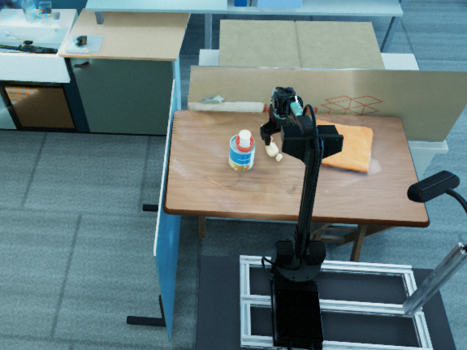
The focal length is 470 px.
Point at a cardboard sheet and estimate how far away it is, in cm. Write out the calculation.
Location: (382, 95)
Edges: (187, 99), (466, 106)
Size in pixels = √((466 - 187)² + (106 - 99)²) = 279 px
True size ≈ 75.7 cm
Depth = focal length · true size / size in pixels = 470 · 75.7 / 279 = 127.5 cm
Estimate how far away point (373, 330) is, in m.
0.99
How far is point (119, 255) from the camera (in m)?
1.84
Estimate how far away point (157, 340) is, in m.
1.63
